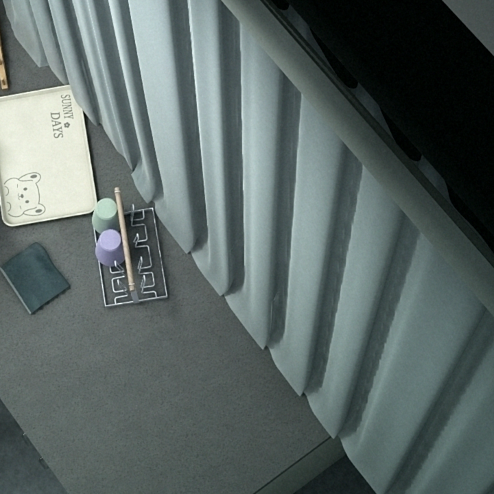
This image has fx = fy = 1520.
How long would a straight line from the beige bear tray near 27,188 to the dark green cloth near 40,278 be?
0.26 m.
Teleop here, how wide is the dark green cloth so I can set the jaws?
0.13 m.
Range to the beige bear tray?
4.11 m.
